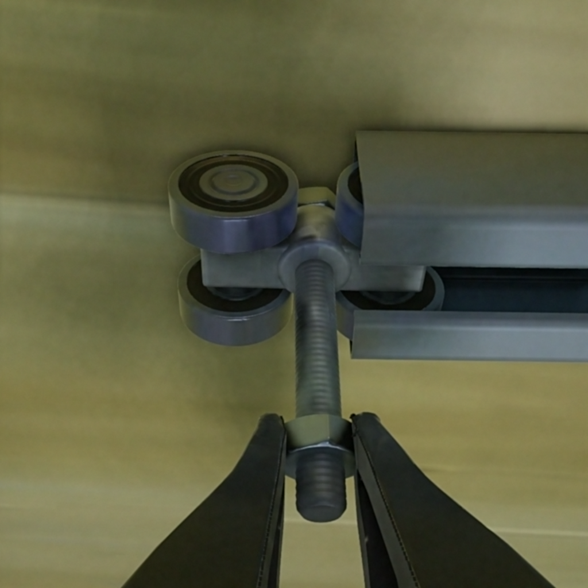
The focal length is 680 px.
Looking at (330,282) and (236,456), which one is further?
(236,456)

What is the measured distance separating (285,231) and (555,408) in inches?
6.14

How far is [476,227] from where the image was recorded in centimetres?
16.8

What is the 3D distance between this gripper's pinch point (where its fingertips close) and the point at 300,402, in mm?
8

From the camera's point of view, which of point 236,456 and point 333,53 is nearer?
point 333,53

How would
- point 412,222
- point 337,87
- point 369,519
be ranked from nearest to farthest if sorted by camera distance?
point 369,519
point 412,222
point 337,87

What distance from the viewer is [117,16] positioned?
0.582 feet

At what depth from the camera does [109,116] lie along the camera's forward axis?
0.196m

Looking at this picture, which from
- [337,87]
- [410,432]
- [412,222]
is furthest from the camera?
[410,432]

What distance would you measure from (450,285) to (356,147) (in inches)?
2.36

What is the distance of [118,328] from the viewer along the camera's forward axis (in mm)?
250

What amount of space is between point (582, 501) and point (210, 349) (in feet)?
0.634

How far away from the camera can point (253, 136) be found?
0.199 m

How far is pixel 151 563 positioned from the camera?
0.313 feet

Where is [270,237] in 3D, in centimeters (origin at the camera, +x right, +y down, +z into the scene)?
(-0.6, -1.5, 18.0)

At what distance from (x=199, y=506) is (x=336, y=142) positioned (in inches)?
4.80

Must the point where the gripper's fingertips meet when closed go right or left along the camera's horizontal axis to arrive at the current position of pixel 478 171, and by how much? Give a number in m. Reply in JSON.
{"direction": "right", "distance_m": 0.043}

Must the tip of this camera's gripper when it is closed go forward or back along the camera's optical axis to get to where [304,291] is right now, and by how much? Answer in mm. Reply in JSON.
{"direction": "forward", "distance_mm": 22}

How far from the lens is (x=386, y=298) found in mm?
203

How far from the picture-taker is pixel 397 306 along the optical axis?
201 mm

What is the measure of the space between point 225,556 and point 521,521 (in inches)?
10.73

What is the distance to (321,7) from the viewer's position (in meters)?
0.175

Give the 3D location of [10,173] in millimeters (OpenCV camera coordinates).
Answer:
(-86, -37, 208)

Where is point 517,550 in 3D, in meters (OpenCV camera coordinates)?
(0.114, 0.131, 0.349)

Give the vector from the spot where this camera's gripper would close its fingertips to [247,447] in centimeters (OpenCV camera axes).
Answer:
(-1.5, -0.2, -2.5)

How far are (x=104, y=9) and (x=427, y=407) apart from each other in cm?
18.7

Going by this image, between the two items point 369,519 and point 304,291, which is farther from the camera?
point 304,291
